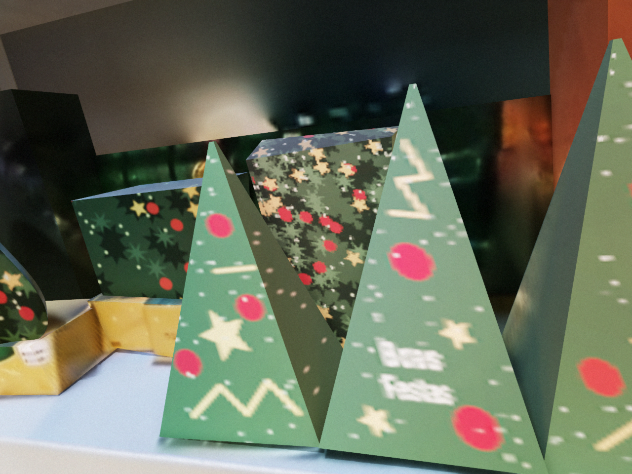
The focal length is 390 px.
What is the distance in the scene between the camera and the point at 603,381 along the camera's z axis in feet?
0.480

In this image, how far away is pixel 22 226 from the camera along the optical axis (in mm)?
341

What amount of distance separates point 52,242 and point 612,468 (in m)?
0.402

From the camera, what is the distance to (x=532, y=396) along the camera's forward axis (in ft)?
0.559

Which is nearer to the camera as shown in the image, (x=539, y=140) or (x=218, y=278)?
(x=218, y=278)

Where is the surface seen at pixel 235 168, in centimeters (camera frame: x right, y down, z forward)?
(-7.1, -6.1, 34.0)

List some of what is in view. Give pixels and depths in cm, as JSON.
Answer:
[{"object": "green gift box", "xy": [427, 311], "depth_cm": 16.1}]

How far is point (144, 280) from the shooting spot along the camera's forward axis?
282mm

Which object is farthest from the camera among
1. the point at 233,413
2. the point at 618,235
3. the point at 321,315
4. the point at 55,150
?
the point at 55,150

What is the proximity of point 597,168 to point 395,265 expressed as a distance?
3.24 inches

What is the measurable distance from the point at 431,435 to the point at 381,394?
0.084 feet

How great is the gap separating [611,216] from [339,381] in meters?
0.125

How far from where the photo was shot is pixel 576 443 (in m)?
0.150

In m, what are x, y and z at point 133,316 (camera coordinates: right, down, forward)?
(-0.134, 0.058, 0.282)

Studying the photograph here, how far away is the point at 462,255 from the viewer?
0.513 ft

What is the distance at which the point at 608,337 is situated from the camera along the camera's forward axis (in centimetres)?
14.5

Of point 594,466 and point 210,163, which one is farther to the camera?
point 210,163

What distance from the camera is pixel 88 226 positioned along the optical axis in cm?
28.4
